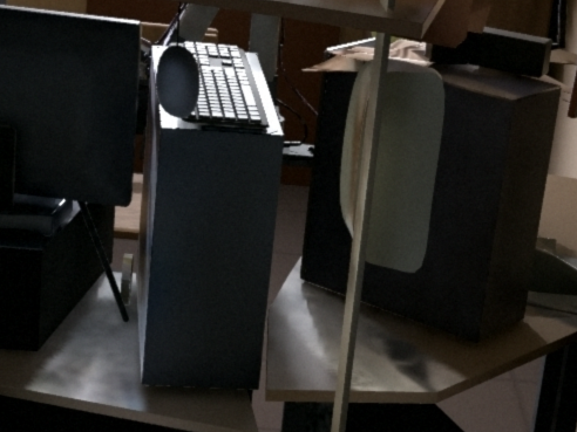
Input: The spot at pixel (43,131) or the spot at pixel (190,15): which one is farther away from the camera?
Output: the spot at pixel (190,15)
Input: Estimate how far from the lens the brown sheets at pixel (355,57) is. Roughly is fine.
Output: about 2.7 meters
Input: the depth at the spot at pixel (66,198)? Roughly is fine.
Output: about 2.7 meters
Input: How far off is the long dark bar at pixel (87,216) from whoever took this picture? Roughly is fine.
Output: about 2.8 meters
